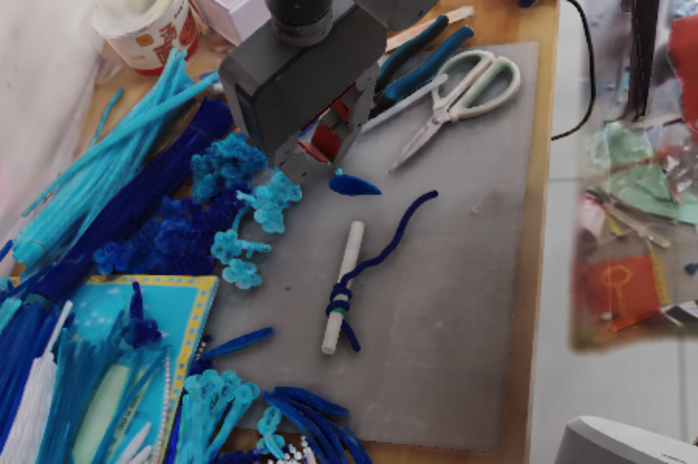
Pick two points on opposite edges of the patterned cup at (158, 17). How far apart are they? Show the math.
Actual size ≈ 10.7 cm
Opposite edges: (110, 44), (187, 1)
Size in pixels = √((187 − 110)² + (44 − 1)²) = 88 px
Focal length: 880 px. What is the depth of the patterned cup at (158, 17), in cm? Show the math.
Distance from the camera = focal length × actual size ÷ size in pixels = 880 × 10.7 ÷ 88 = 107.0 cm
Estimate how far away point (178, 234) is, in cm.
89.7
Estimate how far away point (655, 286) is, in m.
1.477
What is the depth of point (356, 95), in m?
0.808
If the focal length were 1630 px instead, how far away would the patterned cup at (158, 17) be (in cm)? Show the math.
Distance from the camera = focal length × actual size ÷ size in pixels = 1630 × 10.7 ÷ 88 = 198.2 cm
